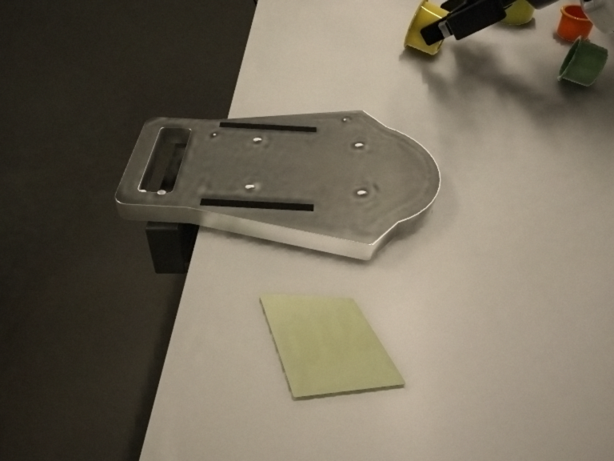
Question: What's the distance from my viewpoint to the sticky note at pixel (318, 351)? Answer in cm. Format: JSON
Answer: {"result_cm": 39.3}

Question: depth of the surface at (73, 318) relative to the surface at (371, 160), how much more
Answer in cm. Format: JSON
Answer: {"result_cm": 61.7}

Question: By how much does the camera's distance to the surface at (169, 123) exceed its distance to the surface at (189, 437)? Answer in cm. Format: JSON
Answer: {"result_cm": 20.4}

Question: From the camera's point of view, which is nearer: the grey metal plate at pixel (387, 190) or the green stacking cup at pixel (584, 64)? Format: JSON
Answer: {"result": "grey metal plate"}

